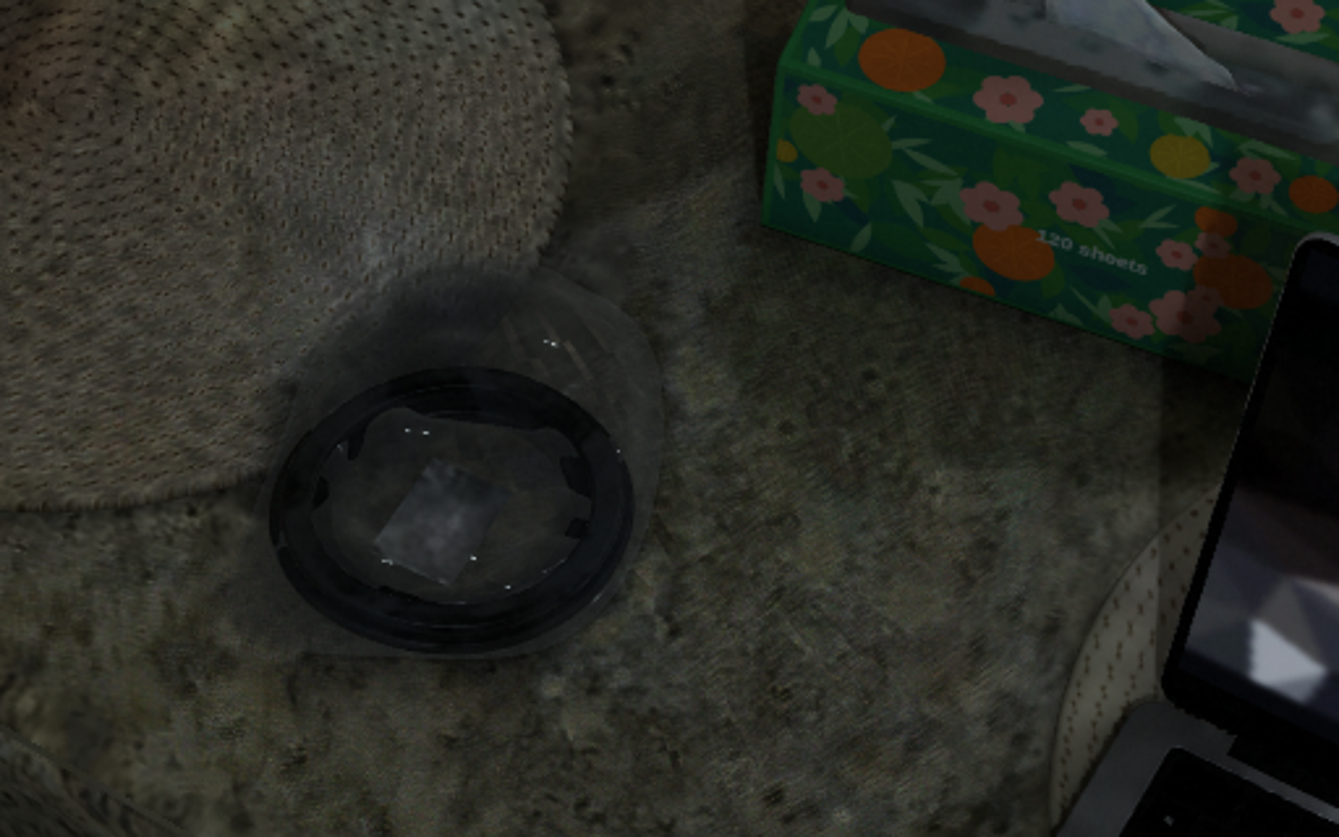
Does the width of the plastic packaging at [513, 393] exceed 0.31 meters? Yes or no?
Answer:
No.
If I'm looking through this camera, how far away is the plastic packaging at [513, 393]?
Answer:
1.5 meters.
